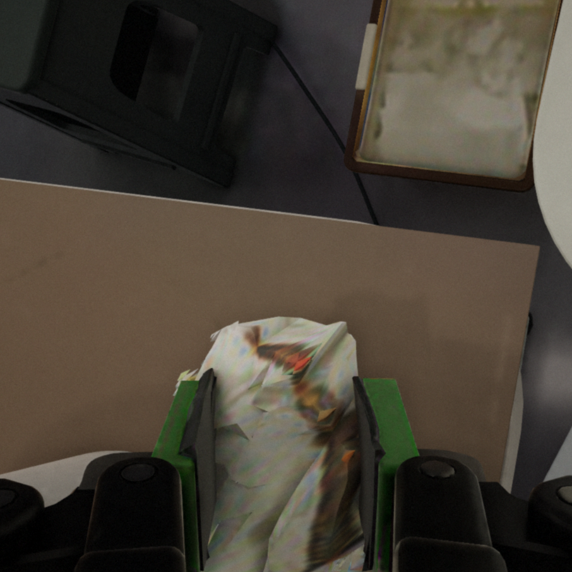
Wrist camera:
The depth at the stool @ <83, 41> is 0.917 m.
The camera is separated from the point at <463, 340> by 0.177 m.
The point at <99, 21> sits 0.927 m from the camera.
Seen from the camera, of the point at <485, 288> and the point at <43, 526> the further one is the point at <485, 288>.
Of the point at <502, 466> and the point at <356, 568>, the one with the larger depth is the point at <502, 466>.
